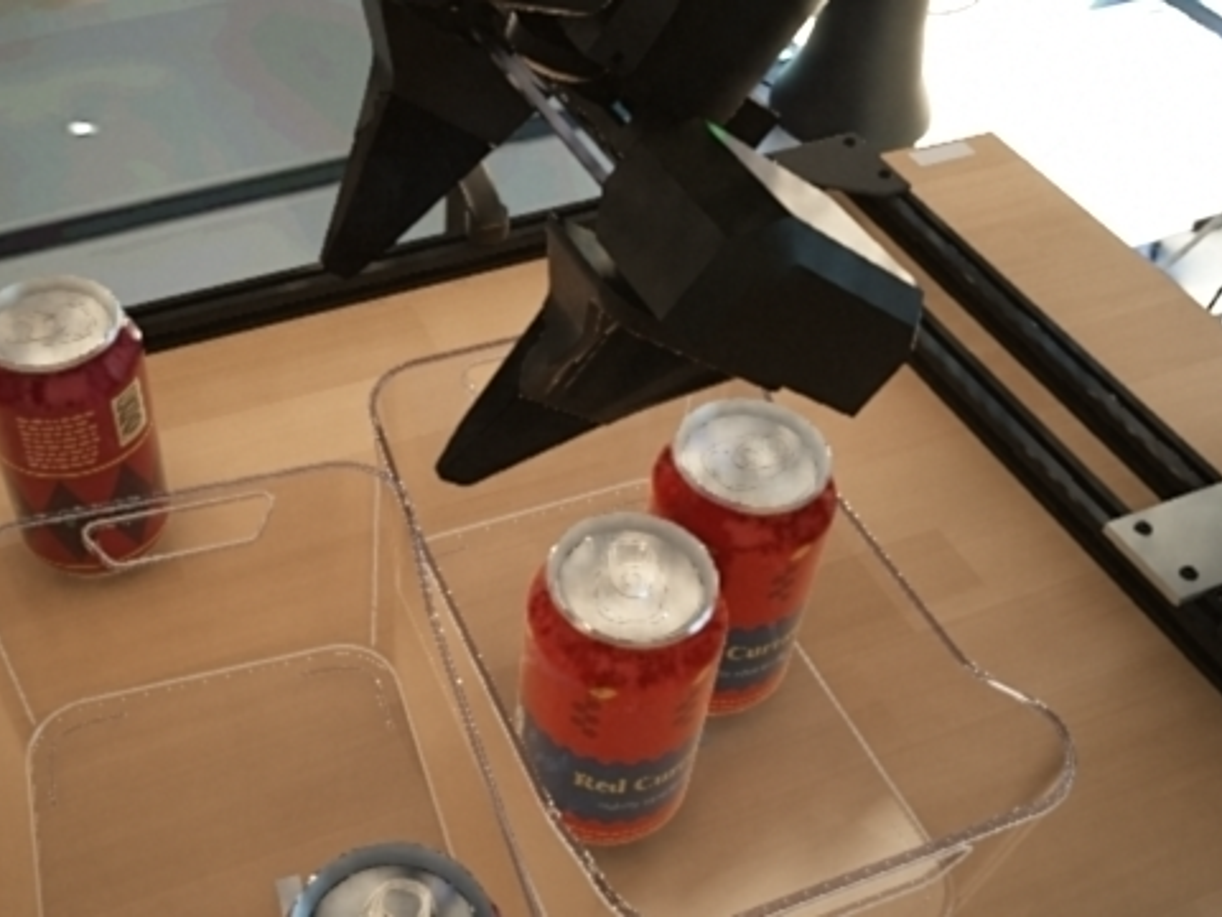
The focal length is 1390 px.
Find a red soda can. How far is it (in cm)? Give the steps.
Location: (619, 732)
Opposite edges: (522, 655), (710, 702)
Apparent span = √((710 - 522)² + (702 - 655)²) = 194 px
Actual span ≈ 6.4 cm
Distance from the camera = focal length · actual span / apparent span = 1390 · 6.4 / 194 = 45.9 cm
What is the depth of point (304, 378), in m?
0.690
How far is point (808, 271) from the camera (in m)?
0.238
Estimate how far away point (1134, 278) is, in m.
0.762
